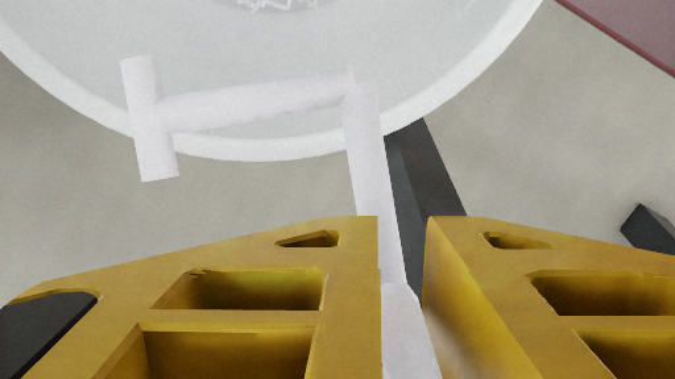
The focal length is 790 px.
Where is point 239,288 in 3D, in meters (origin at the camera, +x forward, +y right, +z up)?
(0.063, -0.008, -0.008)

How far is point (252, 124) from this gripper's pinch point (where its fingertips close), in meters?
0.49

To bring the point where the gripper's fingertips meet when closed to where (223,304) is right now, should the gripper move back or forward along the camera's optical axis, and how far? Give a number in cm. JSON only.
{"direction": "back", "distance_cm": 2.1}

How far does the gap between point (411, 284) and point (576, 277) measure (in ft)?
1.15

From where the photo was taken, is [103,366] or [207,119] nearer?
[103,366]

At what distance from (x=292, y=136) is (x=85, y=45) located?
170 mm

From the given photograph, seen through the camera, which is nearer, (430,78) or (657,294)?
(657,294)

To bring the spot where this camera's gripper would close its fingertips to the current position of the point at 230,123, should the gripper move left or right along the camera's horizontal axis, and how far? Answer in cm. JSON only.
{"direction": "left", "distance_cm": 1.9}

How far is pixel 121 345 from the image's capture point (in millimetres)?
47

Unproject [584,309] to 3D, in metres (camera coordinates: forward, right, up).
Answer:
(0.063, 0.020, -0.010)

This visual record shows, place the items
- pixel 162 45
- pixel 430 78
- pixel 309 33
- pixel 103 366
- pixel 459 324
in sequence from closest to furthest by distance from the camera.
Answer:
pixel 103 366, pixel 459 324, pixel 430 78, pixel 162 45, pixel 309 33

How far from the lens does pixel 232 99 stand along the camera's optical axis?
89 mm

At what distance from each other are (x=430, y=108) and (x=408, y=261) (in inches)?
5.90

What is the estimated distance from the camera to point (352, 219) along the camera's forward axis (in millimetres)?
79

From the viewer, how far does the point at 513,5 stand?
518 millimetres

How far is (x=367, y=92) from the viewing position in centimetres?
9.0

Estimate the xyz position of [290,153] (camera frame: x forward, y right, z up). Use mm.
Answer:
(551, -32, 25)

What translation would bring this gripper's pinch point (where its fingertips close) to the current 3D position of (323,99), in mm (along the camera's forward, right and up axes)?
(4, -8, 18)

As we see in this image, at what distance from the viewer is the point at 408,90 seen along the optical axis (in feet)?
1.81

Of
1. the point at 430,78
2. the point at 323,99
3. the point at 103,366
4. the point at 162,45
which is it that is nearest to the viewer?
the point at 103,366

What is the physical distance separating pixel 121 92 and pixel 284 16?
32.5cm

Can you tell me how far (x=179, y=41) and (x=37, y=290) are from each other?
0.67 metres

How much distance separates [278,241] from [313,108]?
0.081 ft

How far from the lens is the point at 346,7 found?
81.7 cm

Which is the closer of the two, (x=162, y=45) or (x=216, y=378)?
(x=216, y=378)

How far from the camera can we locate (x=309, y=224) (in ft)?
0.25

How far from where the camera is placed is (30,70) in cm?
52.2
